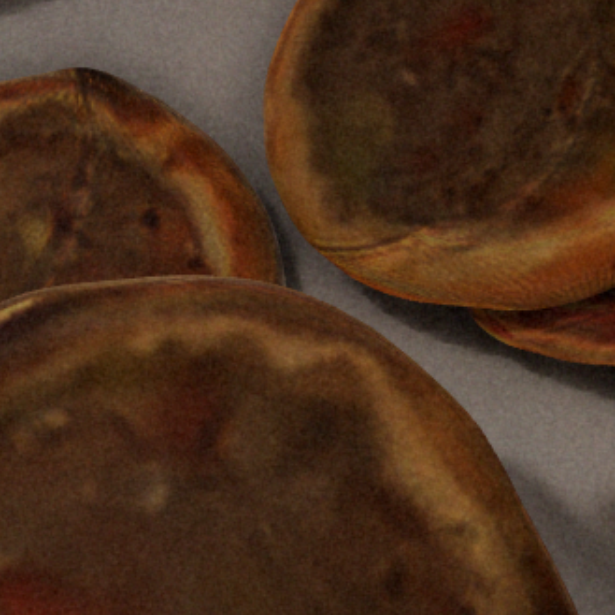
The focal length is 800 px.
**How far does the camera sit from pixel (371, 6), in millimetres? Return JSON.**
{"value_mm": 186}

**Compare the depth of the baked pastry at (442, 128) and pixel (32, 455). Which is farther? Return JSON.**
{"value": "baked pastry at (442, 128)"}

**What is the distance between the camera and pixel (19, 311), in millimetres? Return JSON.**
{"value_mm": 99}

